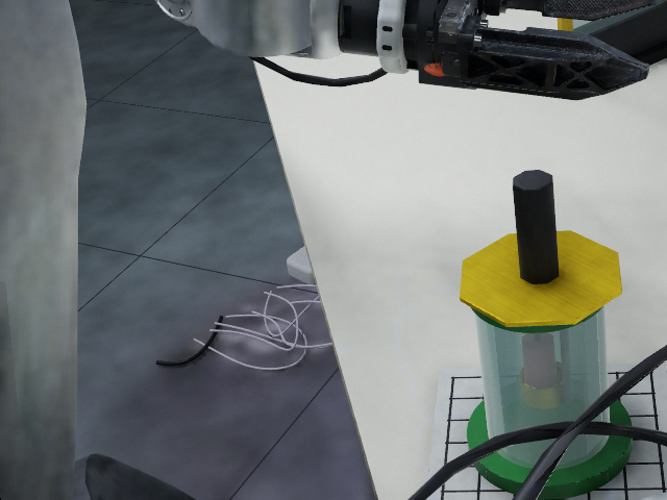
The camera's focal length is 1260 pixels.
[request] For the log: distance between pixel (233,367) and the yellow octagonal utensil seen at (549,276) in cm? Digits only.
[reply] 142.5
[request] From where this photo was taken, how far away is the yellow octagonal utensil seen at (549,276) in cm? Digits only.
[reply] 49.0
[request] Which lies at the greater depth: pixel (233,367) or pixel (606,71)?
[reply] pixel (233,367)
[request] Camera-to-pixel (442,458) range in cm? Digits only.
[reply] 54.7
[request] Relative to pixel (28,258), how far back does pixel (661,421) sit in cm? Digits only.
[reply] 17.8
